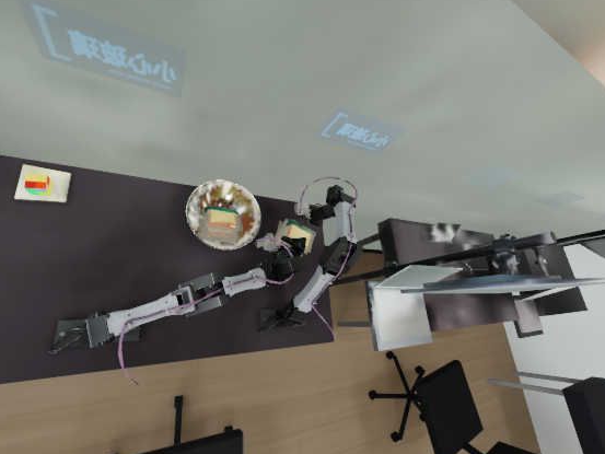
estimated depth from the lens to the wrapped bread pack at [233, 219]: 1.05 m
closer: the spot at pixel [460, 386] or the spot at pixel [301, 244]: The spot at pixel [301, 244]
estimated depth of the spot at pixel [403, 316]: 1.23 m
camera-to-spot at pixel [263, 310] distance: 1.04 m
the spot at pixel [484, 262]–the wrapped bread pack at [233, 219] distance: 1.83 m
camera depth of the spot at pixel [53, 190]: 0.85 m
